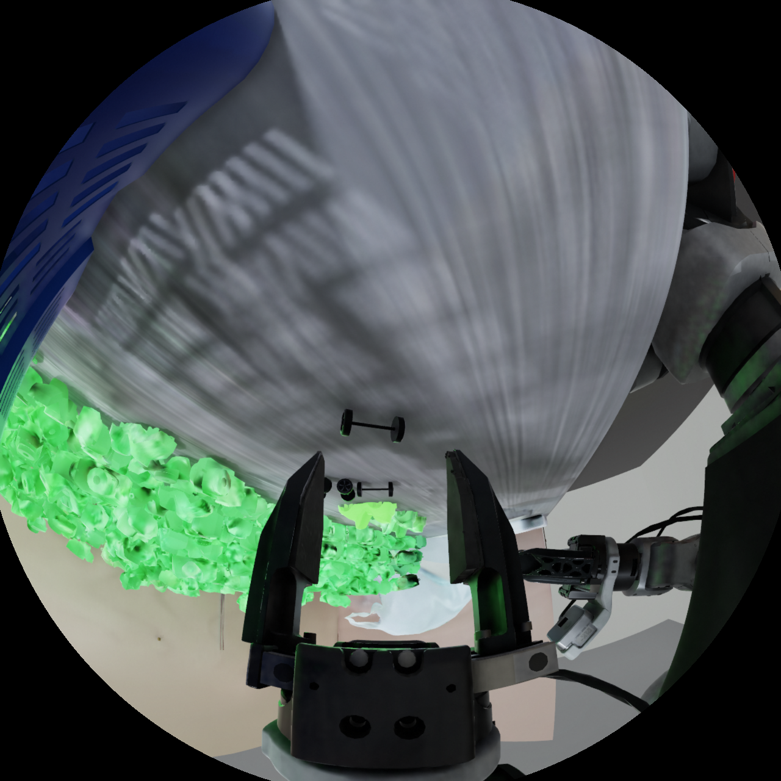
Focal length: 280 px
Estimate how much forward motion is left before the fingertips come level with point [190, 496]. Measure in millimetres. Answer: 13 millimetres
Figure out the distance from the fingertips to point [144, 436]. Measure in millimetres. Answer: 160 millimetres
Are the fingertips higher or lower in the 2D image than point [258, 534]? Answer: higher
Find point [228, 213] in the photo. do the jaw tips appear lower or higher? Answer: lower
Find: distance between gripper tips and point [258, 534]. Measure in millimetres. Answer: 253 millimetres
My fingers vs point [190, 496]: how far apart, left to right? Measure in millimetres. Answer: 168 millimetres left
